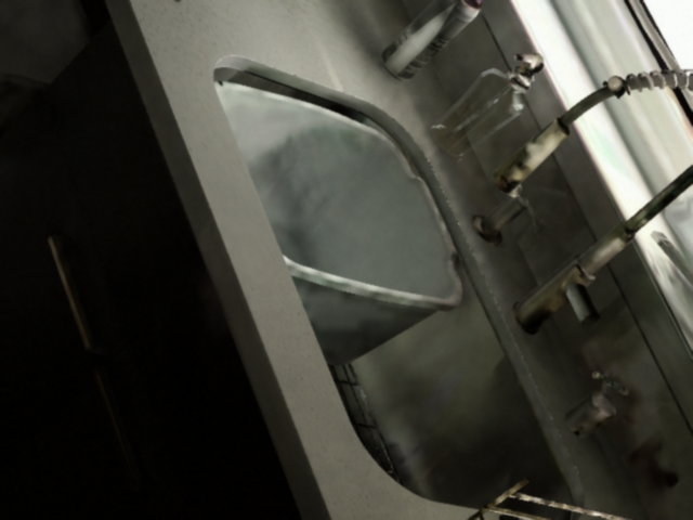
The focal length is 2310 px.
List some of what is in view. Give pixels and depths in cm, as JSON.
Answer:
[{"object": "tall can", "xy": [419, 48], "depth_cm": 319.3}, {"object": "clear soap bottle", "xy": [487, 111], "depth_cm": 312.8}, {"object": "dish rack", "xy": [544, 502], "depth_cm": 252.1}]

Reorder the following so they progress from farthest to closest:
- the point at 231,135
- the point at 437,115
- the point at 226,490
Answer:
1. the point at 437,115
2. the point at 231,135
3. the point at 226,490

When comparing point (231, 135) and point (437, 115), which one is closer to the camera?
point (231, 135)

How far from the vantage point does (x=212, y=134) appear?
278.1 centimetres

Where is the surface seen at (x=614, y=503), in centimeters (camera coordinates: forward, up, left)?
(288.5, -30.4, -33.5)

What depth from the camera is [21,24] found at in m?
3.254

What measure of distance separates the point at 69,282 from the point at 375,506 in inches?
20.69

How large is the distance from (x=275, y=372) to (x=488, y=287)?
1.816 feet

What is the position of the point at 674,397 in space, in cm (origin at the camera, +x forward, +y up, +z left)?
(293.7, -17.4, -41.7)

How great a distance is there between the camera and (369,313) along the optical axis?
2.942m

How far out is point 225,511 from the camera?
2575 mm

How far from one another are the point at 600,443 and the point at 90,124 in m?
0.765

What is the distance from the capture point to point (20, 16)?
326.0 centimetres

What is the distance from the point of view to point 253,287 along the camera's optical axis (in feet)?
8.614

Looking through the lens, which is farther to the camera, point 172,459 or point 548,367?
point 548,367

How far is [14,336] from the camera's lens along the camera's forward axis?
9.531 feet

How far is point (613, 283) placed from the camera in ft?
9.963

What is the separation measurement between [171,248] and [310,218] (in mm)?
498
